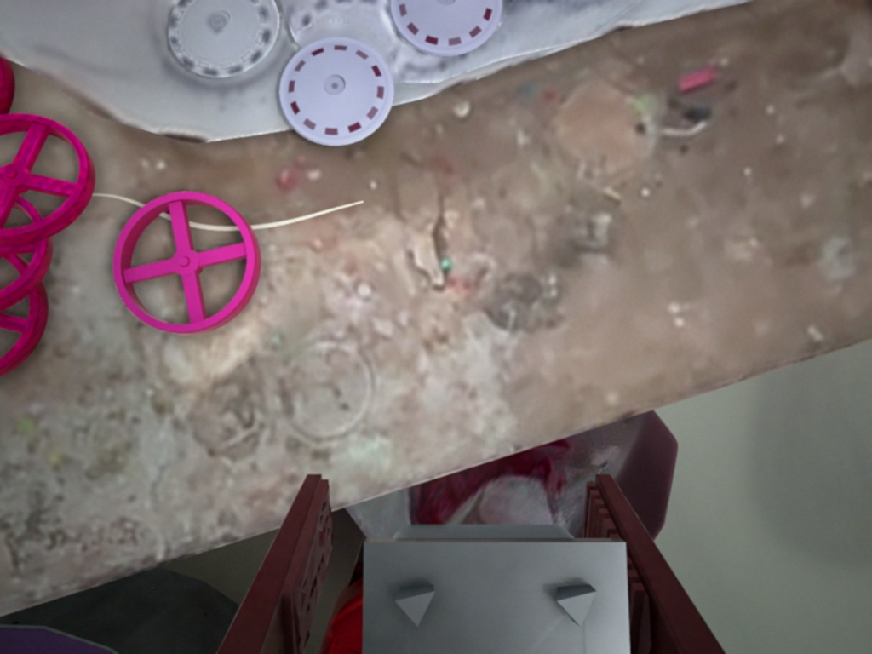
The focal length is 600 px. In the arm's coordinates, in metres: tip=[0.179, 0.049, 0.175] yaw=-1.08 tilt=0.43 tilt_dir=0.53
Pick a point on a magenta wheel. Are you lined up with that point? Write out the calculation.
Magenta wheel: at (126, 241)
Where the gripper would land: (453, 472)
Error right in the image ≈ -0.147 m
Error up in the image ≈ 0.101 m
Image right, in the arm's axes = (cos(yaw), sin(yaw)) = (cos(-1.08), sin(-1.08)) = (0.471, -0.882)
Image up, in the arm's axes = (-sin(yaw), cos(yaw)) = (0.882, 0.471)
Move = error right × image right + error up × image up = -0.147 × (0.471, -0.882) + 0.101 × (0.882, 0.471) = (0.020, 0.177) m
Goal = tip + move = (0.179, 0.049) + (0.020, 0.177) = (0.199, 0.226) m
Length of the move = √(0.020² + 0.177²) = 0.178 m
Lined up (within 0.02 m)? 0.178 ≥ 0.02, so no
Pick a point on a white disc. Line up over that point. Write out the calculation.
White disc: at (330, 71)
Where the gripper would land: (453, 472)
Error right in the image ≈ -0.056 m
Error up in the image ≈ 0.177 m
Image right, in the arm's axes = (cos(yaw), sin(yaw)) = (cos(-1.08), sin(-1.08)) = (0.471, -0.882)
Image up, in the arm's axes = (-sin(yaw), cos(yaw)) = (0.882, 0.471)
Move = error right × image right + error up × image up = -0.056 × (0.471, -0.882) + 0.177 × (0.882, 0.471) = (0.130, 0.133) m
Goal = tip + move = (0.179, 0.049) + (0.130, 0.133) = (0.309, 0.182) m
Length of the move = √(0.130² + 0.133²) = 0.186 m
Lined up before moving (within 0.02 m)? 0.186 ≥ 0.02, so no
